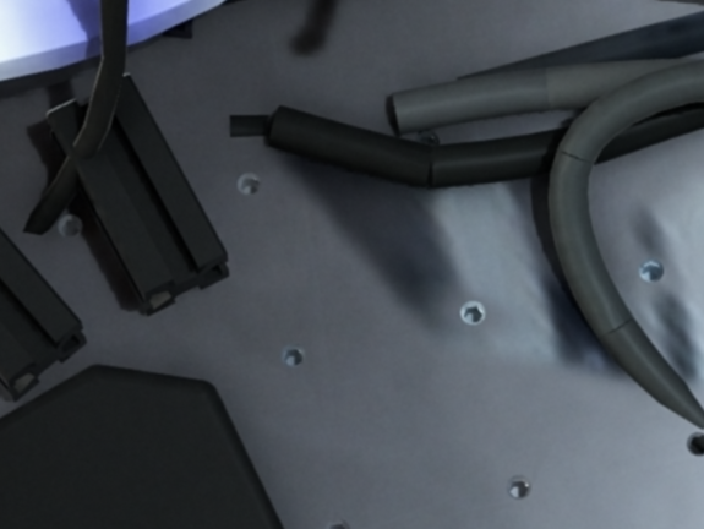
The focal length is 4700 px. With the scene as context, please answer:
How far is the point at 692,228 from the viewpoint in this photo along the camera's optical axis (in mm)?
1029

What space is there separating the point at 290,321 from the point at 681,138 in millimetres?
95

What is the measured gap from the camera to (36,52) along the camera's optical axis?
39.41 inches

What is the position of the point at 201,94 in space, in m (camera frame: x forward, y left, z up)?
(1.040, 0.033, 0.037)

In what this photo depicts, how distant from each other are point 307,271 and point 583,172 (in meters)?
0.07

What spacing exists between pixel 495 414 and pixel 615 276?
41 mm

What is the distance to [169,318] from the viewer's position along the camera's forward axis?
1.03 meters

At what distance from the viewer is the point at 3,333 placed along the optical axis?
39.60 inches

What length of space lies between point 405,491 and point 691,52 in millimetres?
117

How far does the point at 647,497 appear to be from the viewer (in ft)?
3.32

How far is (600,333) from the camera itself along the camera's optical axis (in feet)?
3.34

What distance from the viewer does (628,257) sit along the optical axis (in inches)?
40.45

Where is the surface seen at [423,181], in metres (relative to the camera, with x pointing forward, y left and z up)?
(1.028, -0.016, 0.018)

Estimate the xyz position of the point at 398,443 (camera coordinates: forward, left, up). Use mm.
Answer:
(1017, -10, -39)

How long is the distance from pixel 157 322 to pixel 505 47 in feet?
0.32

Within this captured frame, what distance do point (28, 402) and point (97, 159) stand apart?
59 millimetres

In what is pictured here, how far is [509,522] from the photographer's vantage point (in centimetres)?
101.2

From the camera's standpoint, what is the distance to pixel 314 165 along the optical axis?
103.5 centimetres
